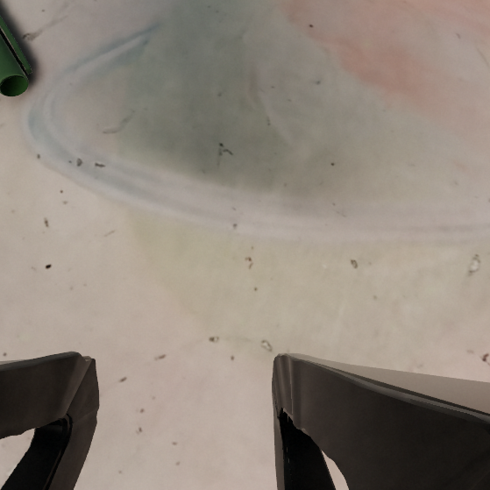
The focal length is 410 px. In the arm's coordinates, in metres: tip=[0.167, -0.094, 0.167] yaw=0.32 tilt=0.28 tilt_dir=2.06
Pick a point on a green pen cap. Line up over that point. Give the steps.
Green pen cap: pixel (5, 66)
Going straight down, the gripper lands at: (221, 346)
Error right in the image ≈ -0.090 m
Error up in the image ≈ 0.115 m
Image right, in the arm's axes = (cos(yaw), sin(yaw)) = (cos(0.32), sin(0.32)) = (0.949, 0.315)
Image up, in the arm's axes = (-sin(yaw), cos(yaw)) = (-0.315, 0.949)
Move = error right × image right + error up × image up = -0.090 × (0.949, 0.315) + 0.115 × (-0.315, 0.949) = (-0.122, 0.081) m
Target = tip + move = (0.167, -0.094) + (-0.122, 0.081) = (0.045, -0.013) m
Distance to move = √((-0.122)² + 0.081²) = 0.146 m
Already lined up (within 0.02 m)? 0.146 ≥ 0.02, so no
